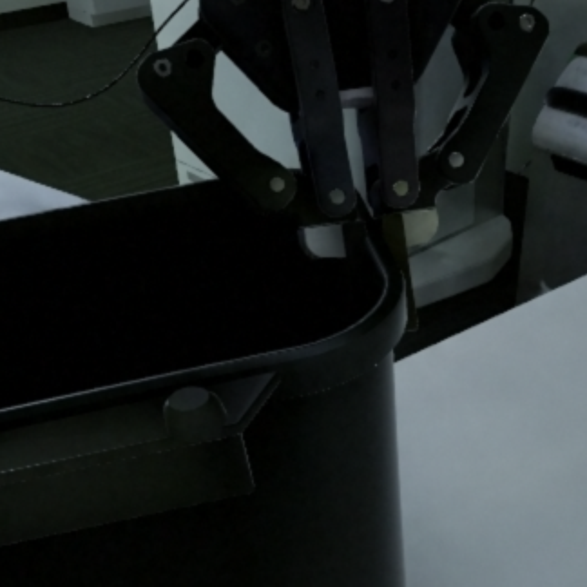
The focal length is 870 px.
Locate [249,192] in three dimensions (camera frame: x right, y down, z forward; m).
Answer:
(-0.013, -0.030, 0.265)

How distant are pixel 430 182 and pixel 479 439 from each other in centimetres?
22.7

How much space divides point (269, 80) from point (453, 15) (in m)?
0.06

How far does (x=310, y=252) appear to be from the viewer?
0.28 metres

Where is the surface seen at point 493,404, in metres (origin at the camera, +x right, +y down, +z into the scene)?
(0.113, 0.063, 0.490)

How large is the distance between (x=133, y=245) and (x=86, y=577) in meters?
0.12

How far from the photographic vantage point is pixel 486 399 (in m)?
0.49

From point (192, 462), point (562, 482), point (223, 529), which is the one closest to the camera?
point (192, 462)

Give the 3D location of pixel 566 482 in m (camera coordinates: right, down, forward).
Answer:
(0.136, 0.095, 0.429)

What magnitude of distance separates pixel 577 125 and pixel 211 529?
176.0cm

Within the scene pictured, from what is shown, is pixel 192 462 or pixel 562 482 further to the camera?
pixel 562 482

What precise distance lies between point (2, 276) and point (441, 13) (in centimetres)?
18.1

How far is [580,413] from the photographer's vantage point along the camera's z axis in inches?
18.76

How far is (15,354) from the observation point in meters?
0.34

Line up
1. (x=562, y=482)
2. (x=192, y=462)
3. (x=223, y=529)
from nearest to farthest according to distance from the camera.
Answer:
1. (x=192, y=462)
2. (x=223, y=529)
3. (x=562, y=482)

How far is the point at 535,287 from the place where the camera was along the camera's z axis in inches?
81.50

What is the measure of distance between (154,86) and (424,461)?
26.6cm

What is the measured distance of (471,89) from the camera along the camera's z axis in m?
0.29

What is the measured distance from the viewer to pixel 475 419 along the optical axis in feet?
1.57

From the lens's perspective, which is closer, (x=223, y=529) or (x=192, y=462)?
(x=192, y=462)

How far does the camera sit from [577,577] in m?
0.38

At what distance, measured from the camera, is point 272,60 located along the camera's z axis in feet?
0.88
